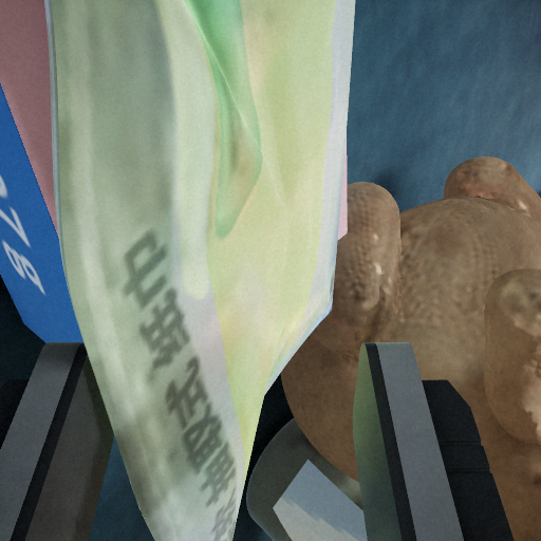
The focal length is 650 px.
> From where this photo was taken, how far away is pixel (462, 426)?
8.6 cm
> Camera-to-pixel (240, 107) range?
10.1 cm
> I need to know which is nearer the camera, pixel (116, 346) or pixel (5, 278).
pixel (116, 346)
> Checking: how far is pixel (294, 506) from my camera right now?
24.6 cm
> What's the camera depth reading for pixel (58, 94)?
6.9 cm
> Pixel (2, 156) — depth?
11.2 cm
